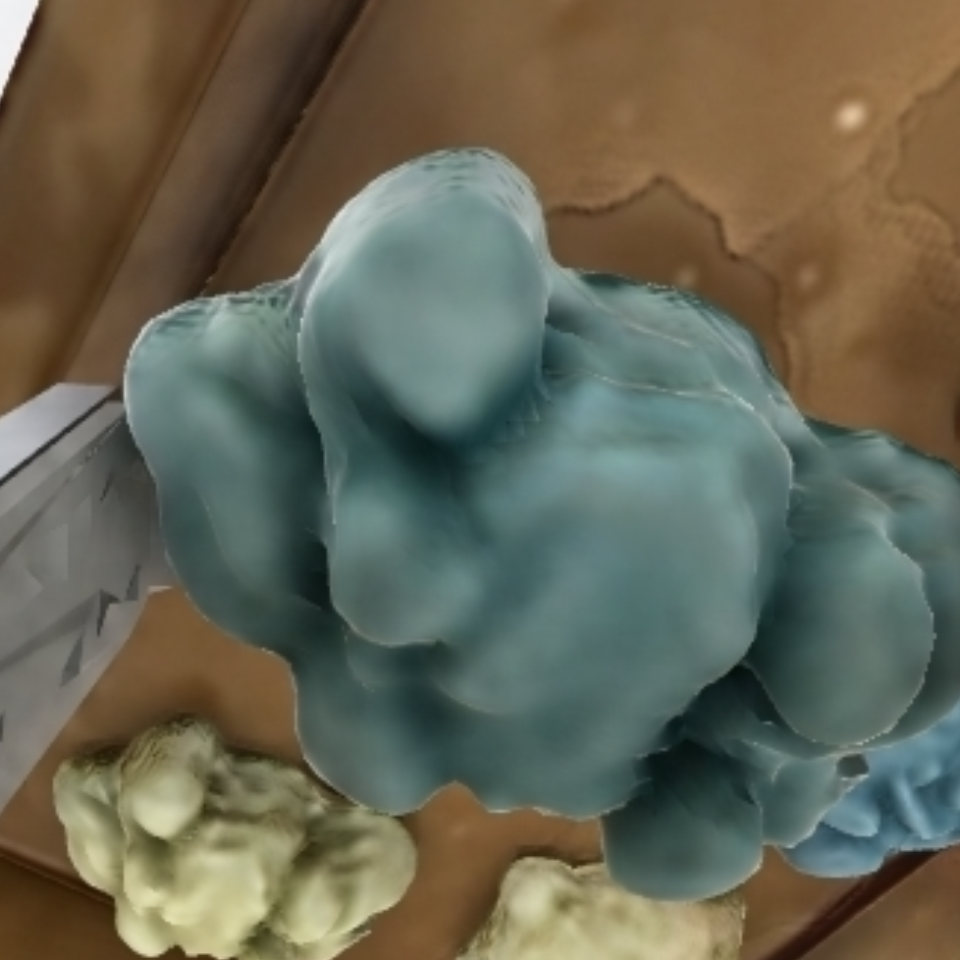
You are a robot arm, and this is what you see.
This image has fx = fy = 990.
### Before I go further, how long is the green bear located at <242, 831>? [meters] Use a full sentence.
The longest measurement of the green bear located at <242, 831> is around 0.058 m.

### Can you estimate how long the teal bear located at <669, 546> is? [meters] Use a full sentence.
At full length, the teal bear located at <669, 546> measures close to 0.056 m.

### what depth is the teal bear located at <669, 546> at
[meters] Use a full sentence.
The distance between the camera and the teal bear located at <669, 546> comes out to 0.050 m.

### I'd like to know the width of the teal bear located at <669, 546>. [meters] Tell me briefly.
The teal bear located at <669, 546> is roughly 0.037 m across.

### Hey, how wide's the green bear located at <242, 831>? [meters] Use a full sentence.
The physical width of the green bear located at <242, 831> comes out to 0.034 m.

